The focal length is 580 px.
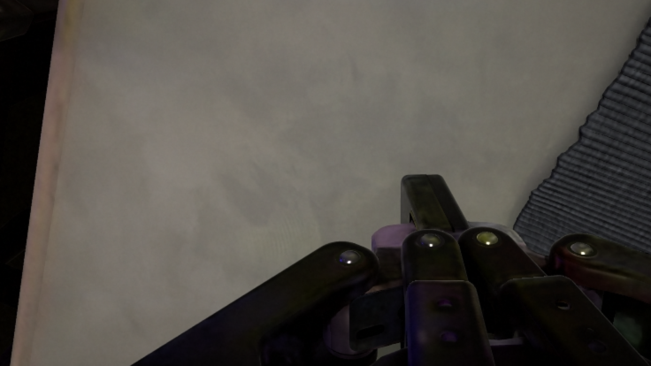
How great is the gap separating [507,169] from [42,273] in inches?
8.43

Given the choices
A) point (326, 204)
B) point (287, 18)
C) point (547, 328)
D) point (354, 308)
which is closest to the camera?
point (547, 328)

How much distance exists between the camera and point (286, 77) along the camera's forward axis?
0.23 metres

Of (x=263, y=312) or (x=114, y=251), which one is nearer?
(x=263, y=312)

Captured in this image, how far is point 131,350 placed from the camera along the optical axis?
28.4cm

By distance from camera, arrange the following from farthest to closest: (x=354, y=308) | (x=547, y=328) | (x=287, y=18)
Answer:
(x=287, y=18) > (x=354, y=308) > (x=547, y=328)

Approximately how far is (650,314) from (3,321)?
1.39 m

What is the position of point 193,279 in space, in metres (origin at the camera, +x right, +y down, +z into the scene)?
(-0.060, 0.044, 0.265)

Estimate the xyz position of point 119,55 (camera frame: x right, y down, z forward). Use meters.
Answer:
(-0.081, -0.050, 0.227)

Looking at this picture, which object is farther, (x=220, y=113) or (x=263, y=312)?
(x=220, y=113)

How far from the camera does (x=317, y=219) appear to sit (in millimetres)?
248

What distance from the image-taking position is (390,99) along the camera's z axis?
0.23 m

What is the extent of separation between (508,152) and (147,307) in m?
0.18

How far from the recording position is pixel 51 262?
26.8 cm

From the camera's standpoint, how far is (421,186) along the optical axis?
0.514 feet

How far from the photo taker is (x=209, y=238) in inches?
10.08

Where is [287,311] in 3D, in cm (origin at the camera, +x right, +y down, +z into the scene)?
(-0.7, 2.3, 10.4)

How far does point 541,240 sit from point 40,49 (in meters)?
0.43

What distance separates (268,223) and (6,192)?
3.461ft

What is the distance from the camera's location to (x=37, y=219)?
0.853 feet

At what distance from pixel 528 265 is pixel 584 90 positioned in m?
0.13

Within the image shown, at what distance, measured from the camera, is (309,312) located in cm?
10.7

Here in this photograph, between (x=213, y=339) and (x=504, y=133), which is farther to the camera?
(x=504, y=133)
